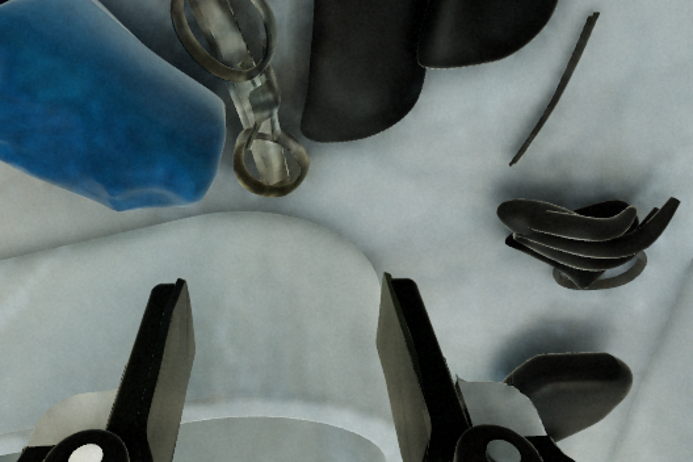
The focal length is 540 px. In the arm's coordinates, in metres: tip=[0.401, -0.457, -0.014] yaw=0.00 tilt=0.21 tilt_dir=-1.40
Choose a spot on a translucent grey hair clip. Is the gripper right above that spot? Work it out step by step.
Translucent grey hair clip: at (255, 103)
Going straight down, the gripper lands at: (275, 145)
Error right in the picture: about -0.006 m
Error up in the picture: about 0.017 m
Picture right, in the arm's axes = (cos(yaw), sin(yaw)) = (cos(0.00), sin(0.00)) = (1.000, 0.000)
Picture up, in the arm's axes = (-sin(yaw), cos(yaw)) = (0.000, 1.000)
Move = error right * picture right + error up * picture up = -0.006 * (1.000, 0.000) + 0.017 * (0.000, 1.000) = (-0.006, 0.017) m
New position = tip + move = (0.401, -0.457) + (-0.006, 0.017) = (0.395, -0.440) m
Distance to move = sqrt((-0.006)^2 + 0.017^2) = 0.018 m
Lined up (within 0.02 m)? 0.018 < 0.02, so yes
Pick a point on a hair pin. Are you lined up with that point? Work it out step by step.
Hair pin: at (579, 43)
Going straight down, the gripper lands at: (275, 145)
Error right in the picture: about 0.086 m
Error up in the picture: about 0.028 m
Picture right, in the arm's axes = (cos(yaw), sin(yaw)) = (cos(0.00), sin(0.00)) = (1.000, 0.000)
Picture up, in the arm's axes = (-sin(yaw), cos(yaw)) = (0.000, 1.000)
Move = error right * picture right + error up * picture up = 0.086 * (1.000, 0.000) + 0.028 * (0.000, 1.000) = (0.086, 0.028) m
New position = tip + move = (0.401, -0.457) + (0.086, 0.028) = (0.487, -0.429) m
Distance to move = sqrt(0.086^2 + 0.028^2) = 0.090 m
Lined up (within 0.02 m)? 0.090 >= 0.02, so no
